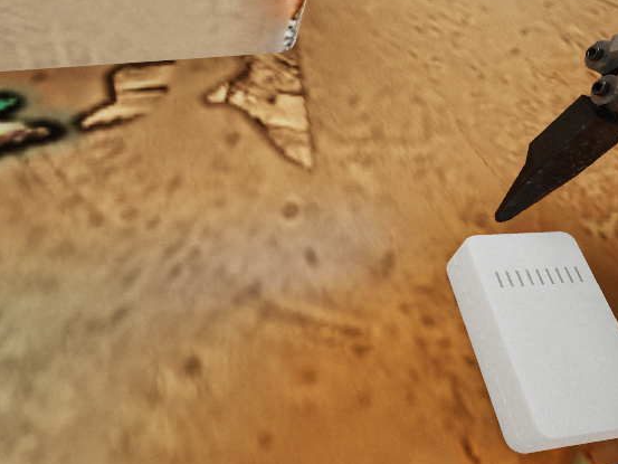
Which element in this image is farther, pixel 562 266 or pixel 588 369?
pixel 562 266

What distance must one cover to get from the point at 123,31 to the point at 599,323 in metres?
0.23

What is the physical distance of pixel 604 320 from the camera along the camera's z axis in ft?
0.63

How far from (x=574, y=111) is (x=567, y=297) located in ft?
0.23

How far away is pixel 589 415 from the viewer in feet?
0.55

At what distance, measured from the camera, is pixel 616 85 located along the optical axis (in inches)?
6.32

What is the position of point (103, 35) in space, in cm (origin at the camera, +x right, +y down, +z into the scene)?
(-9.0, -8.7, 22.9)

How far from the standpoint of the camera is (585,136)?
0.18m

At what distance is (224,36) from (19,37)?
87 millimetres

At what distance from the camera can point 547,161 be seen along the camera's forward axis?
18.9 centimetres

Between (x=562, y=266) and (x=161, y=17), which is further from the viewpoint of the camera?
(x=161, y=17)

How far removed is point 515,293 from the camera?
0.19 meters

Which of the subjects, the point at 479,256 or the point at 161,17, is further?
the point at 161,17

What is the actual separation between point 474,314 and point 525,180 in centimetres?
5.6

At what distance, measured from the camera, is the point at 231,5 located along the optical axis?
0.23 metres

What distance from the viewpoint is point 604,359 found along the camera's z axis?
18.2 cm

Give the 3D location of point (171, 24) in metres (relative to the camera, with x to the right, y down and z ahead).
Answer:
(-0.062, -0.094, 0.234)

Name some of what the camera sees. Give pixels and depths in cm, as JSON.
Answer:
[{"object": "white adapter casing", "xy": [520, 281], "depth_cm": 19.5}]
